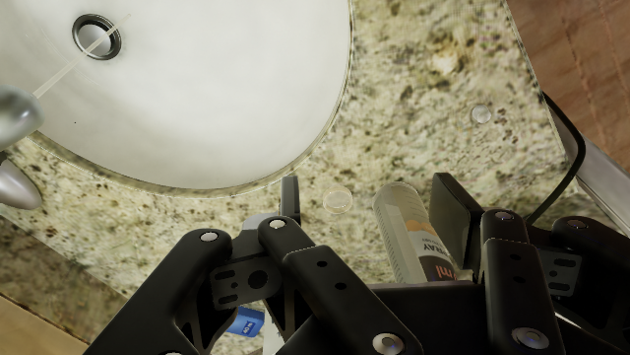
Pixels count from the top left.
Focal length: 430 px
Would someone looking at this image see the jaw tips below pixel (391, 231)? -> no
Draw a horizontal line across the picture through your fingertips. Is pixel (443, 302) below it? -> yes
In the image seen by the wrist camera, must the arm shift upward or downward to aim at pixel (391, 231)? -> down
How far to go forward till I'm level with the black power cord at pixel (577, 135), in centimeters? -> 29.7 cm
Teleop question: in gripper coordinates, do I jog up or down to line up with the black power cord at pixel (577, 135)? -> down
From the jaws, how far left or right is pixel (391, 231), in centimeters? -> right by 6.8 cm
